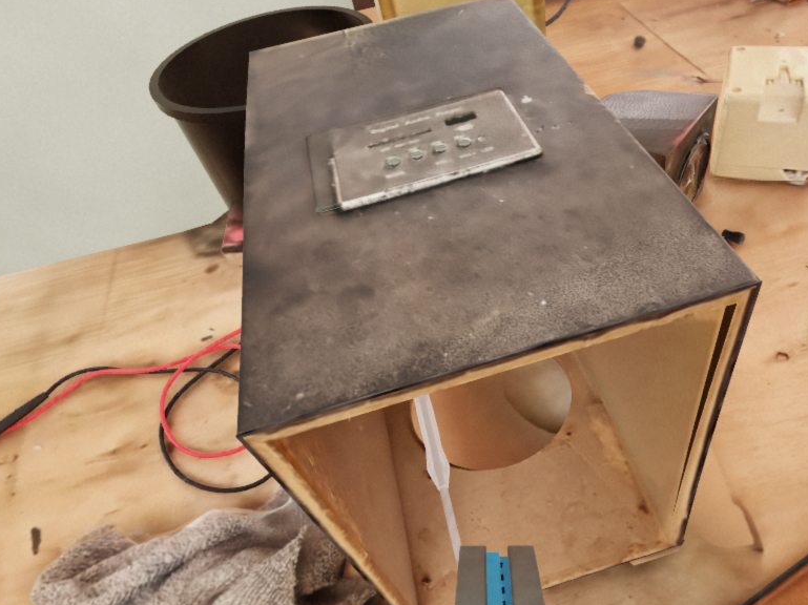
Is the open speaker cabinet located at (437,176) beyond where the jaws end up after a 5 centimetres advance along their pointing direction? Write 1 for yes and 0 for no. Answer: 1
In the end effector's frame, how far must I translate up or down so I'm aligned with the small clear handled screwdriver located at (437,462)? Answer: down 6.9 centimetres
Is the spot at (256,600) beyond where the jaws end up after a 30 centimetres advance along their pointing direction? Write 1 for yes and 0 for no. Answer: 0
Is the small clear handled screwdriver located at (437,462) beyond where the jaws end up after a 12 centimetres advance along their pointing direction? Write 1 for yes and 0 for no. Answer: 1
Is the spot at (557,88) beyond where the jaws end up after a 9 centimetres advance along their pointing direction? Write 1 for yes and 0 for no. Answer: 1
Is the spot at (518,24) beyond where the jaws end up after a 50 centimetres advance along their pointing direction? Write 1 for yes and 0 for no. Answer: 0
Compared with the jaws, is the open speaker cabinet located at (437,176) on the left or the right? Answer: left
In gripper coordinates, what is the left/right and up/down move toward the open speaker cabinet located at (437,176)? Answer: left 1.9 centimetres and up 9.4 centimetres
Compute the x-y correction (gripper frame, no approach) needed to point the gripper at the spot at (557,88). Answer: right 3.0 centimetres and up 13.3 centimetres
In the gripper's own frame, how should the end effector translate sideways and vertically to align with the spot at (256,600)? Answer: left 12.4 centimetres and down 12.9 centimetres
